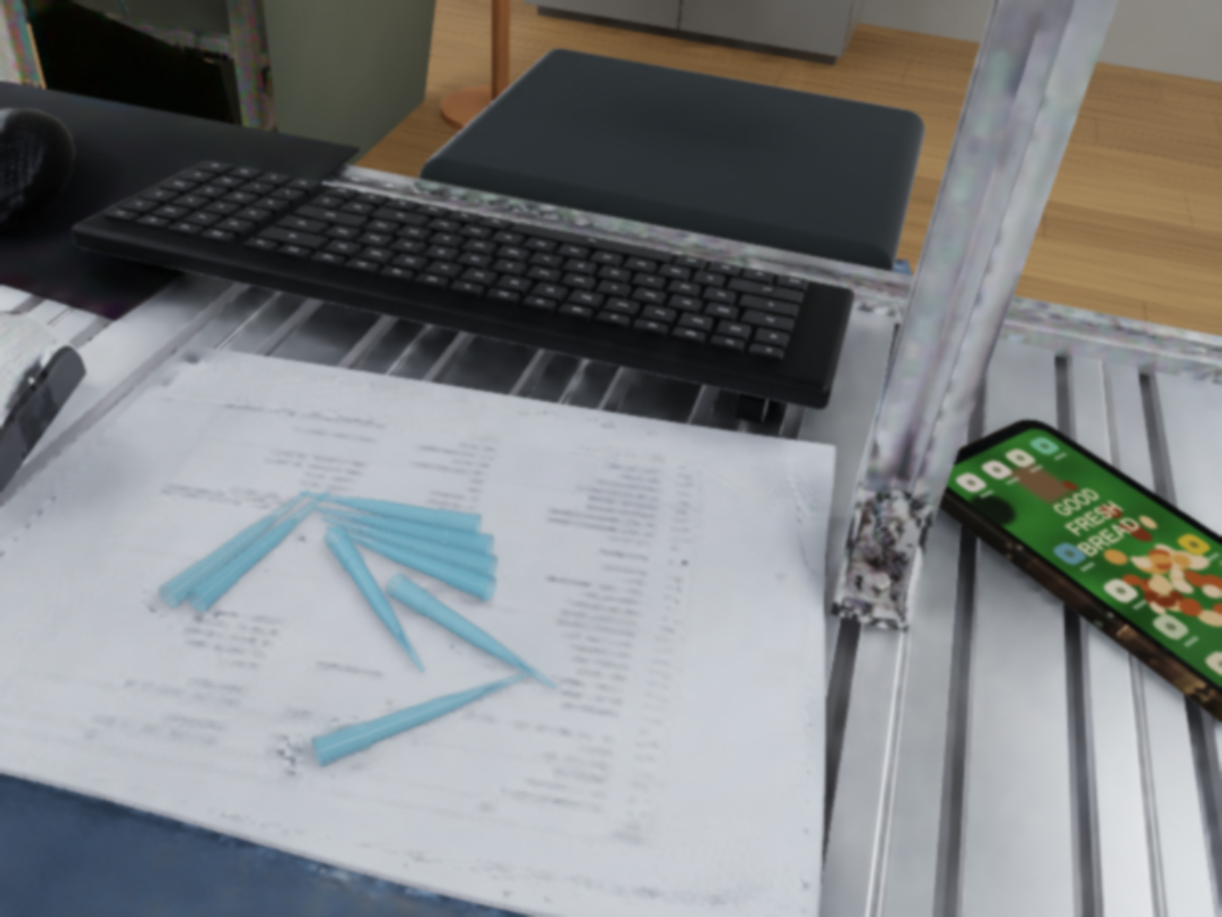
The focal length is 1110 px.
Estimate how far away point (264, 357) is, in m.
0.503
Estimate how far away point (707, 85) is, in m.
1.536
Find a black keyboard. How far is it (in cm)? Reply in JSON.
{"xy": [174, 218], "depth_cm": 54.0}
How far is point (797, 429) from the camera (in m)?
0.504
